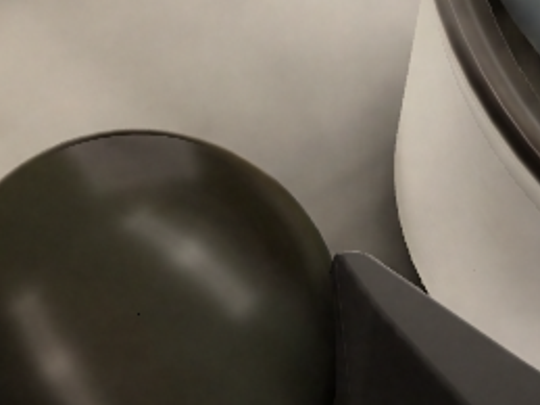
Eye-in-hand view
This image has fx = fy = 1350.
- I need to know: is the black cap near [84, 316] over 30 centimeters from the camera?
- Nope
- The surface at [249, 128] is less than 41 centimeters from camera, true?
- Yep
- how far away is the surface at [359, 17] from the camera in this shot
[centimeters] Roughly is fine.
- 21 centimeters
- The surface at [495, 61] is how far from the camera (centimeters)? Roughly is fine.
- 13 centimeters
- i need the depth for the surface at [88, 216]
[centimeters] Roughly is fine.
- 12 centimeters
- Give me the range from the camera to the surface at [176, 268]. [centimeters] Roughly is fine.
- 12 centimeters
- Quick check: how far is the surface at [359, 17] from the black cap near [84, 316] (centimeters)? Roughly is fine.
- 11 centimeters
